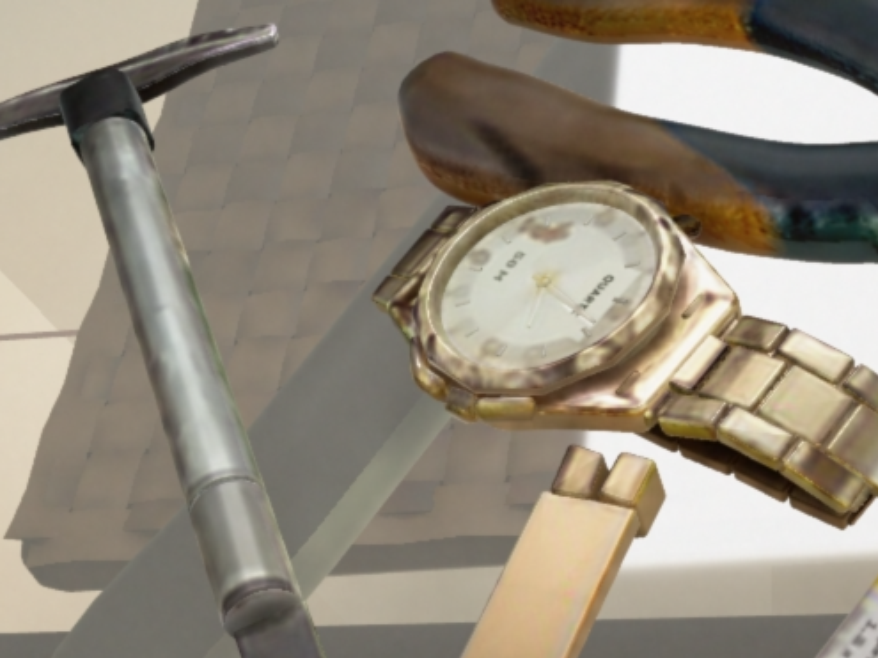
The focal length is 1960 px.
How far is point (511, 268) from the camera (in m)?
0.31
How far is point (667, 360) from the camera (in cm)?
29.7
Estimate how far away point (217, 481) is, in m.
0.31
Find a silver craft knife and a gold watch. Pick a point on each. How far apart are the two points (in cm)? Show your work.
Silver craft knife: at (126, 210), depth ≈ 35.3 cm
Gold watch: at (598, 297), depth ≈ 30.4 cm
Gap across the image ≈ 8.4 cm
Depth gap = 35.3 - 30.4 = 4.9 cm
Straight-line distance = √(gap across the image² + depth gap²) = √(8.4² + 4.9²) = 9.7 cm
